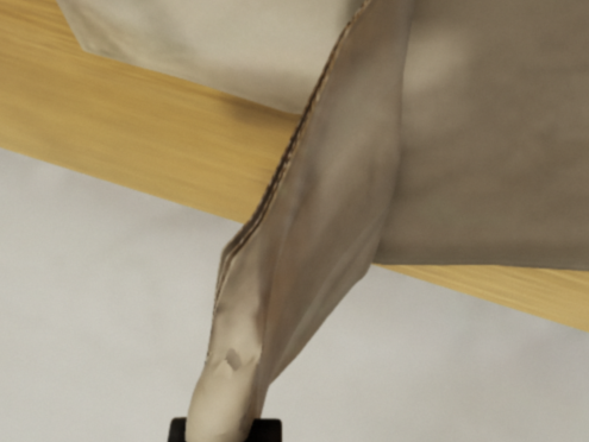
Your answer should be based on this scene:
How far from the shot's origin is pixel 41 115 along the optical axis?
0.288 meters

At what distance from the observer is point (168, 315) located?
326 mm

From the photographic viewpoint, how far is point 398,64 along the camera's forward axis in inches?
6.03

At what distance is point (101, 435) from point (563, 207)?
22.0 cm

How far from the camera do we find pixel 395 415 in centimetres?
31.8

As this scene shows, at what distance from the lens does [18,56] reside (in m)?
0.252

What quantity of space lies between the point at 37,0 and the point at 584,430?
0.302 meters

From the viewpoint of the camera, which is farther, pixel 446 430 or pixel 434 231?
pixel 446 430

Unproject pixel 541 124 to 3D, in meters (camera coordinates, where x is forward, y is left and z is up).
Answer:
(0.173, -0.063, 0.025)

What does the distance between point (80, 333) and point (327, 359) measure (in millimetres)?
120

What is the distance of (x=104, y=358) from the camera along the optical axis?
31.4 centimetres

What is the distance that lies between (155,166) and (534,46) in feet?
0.603

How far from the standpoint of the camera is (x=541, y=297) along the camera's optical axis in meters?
0.302

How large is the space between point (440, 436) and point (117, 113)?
0.207m

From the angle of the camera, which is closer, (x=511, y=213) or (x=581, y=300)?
(x=511, y=213)

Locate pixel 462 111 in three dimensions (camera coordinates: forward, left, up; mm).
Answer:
(168, -41, 27)

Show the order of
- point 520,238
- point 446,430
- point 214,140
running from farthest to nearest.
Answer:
point 446,430 → point 214,140 → point 520,238

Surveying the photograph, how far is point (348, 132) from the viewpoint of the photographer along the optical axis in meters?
0.144

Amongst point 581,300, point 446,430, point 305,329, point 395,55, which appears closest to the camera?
point 395,55

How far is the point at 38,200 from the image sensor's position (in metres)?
0.345

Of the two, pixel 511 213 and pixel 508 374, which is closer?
pixel 511 213

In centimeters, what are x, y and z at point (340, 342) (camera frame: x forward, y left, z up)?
(33.0, -2.3, -6.0)

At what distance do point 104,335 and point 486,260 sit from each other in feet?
0.621
